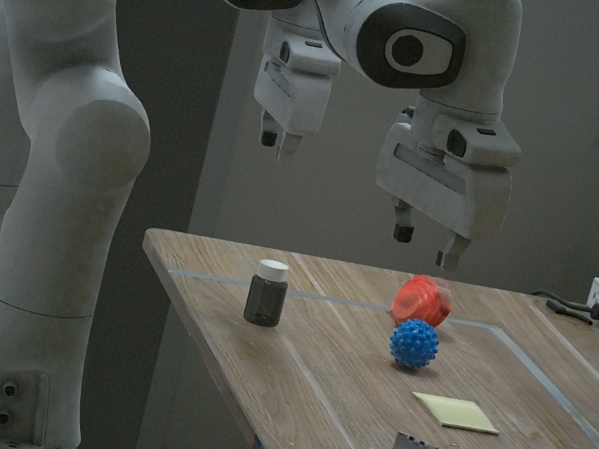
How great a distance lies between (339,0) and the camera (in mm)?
2800

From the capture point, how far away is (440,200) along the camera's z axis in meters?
2.780

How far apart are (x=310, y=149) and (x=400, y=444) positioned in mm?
2049

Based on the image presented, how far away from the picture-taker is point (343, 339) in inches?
135.88

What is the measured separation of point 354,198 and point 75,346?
2.372 meters

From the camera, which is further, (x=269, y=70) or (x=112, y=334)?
(x=112, y=334)

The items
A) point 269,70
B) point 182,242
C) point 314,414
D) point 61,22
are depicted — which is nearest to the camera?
point 61,22

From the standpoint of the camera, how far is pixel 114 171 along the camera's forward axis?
8.514 ft

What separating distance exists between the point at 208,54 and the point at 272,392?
5.991ft

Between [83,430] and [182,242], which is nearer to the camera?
[182,242]

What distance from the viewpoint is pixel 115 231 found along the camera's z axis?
4.958 meters

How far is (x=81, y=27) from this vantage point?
2.637 meters

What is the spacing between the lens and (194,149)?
494.8 cm

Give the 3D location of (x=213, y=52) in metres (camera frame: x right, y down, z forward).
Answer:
(-0.155, -0.313, 4.905)

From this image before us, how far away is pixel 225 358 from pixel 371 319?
0.382m

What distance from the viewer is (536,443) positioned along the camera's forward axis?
126.33 inches

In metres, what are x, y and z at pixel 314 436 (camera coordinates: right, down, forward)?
(0.017, 0.238, 3.027)
